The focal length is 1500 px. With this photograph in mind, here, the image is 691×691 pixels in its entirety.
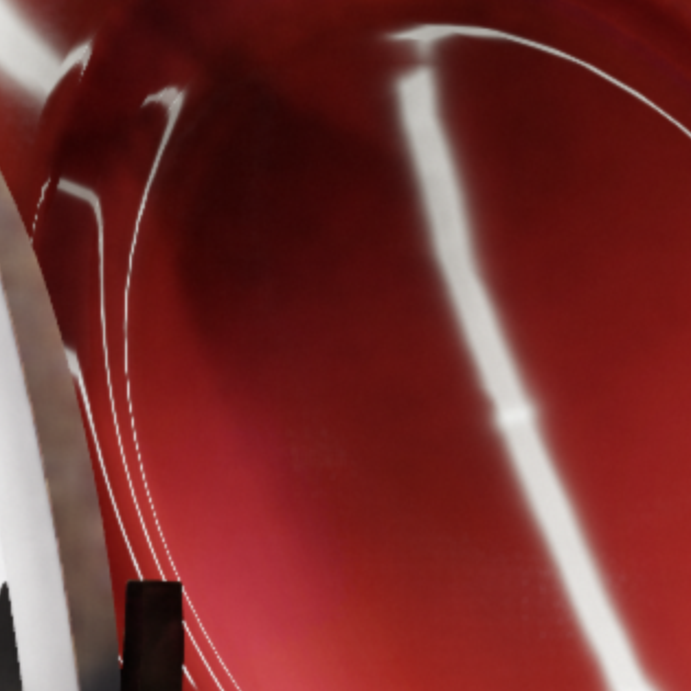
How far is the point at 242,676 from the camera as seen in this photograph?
29.8 centimetres

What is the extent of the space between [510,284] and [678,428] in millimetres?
32

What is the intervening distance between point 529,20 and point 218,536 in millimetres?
125

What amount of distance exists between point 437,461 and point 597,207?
0.05 m

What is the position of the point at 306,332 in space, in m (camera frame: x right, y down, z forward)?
(-0.007, -0.002, 0.253)

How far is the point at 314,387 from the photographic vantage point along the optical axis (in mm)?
255

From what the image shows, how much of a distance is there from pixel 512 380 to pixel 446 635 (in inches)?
2.00

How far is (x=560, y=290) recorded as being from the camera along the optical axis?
214mm

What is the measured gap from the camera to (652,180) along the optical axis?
0.20m

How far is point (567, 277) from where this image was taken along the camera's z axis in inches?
8.38

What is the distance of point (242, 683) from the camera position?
11.76 inches

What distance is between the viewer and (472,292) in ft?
0.74

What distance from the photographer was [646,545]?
21.6 cm

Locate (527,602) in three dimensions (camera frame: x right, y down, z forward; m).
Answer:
(0.028, 0.040, 0.235)

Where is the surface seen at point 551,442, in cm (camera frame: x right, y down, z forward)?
(3.0, 1.4, 22.2)

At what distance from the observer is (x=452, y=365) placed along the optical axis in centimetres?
23.1
